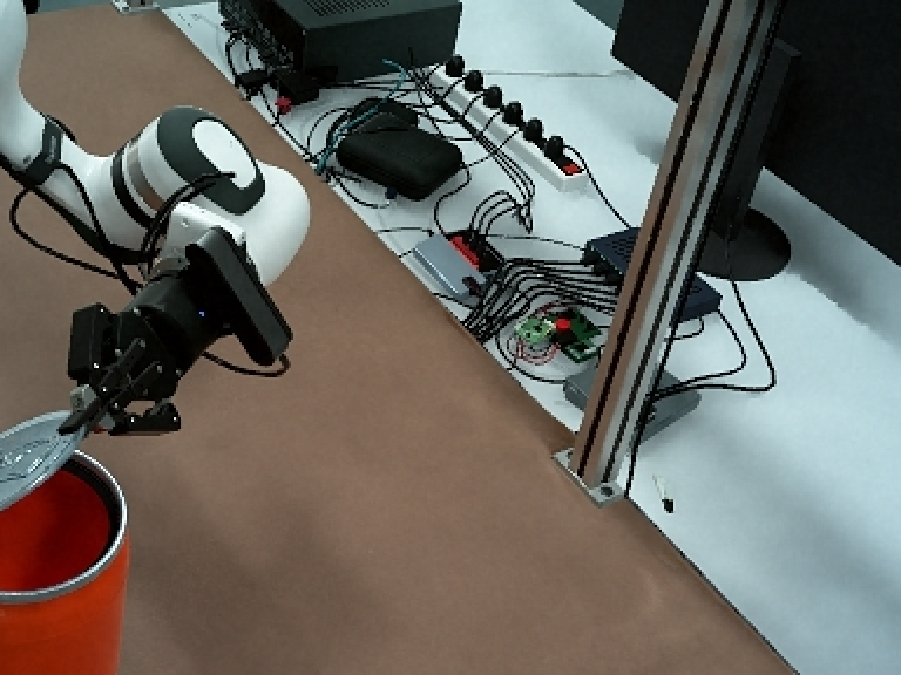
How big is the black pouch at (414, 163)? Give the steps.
Actual size ~ 14.9 cm
Endpoints: (352, 134), (450, 180)
Size in pixels = sqrt((450 - 352)**2 + (180 - 134)**2) = 108 px
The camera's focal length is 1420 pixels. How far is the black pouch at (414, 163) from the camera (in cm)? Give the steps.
Depth = focal length * actual size / size in pixels = 1420 * 14.9 / 108 = 195.9 cm
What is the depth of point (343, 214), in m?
1.880
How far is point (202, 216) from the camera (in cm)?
117.6
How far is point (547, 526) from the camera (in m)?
1.481
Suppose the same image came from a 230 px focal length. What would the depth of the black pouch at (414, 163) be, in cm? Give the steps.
Depth = focal length * actual size / size in pixels = 230 * 14.9 / 108 = 31.7 cm
